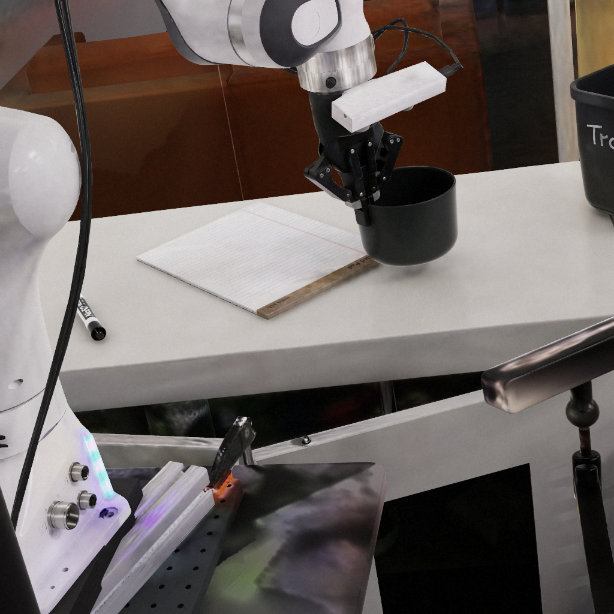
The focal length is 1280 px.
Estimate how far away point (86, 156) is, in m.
0.987
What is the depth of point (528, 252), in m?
1.591
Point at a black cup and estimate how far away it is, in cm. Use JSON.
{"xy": [405, 223], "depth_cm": 150.9}
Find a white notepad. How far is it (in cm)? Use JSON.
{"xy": [312, 260], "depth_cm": 165.0}
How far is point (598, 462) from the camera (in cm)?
107.7
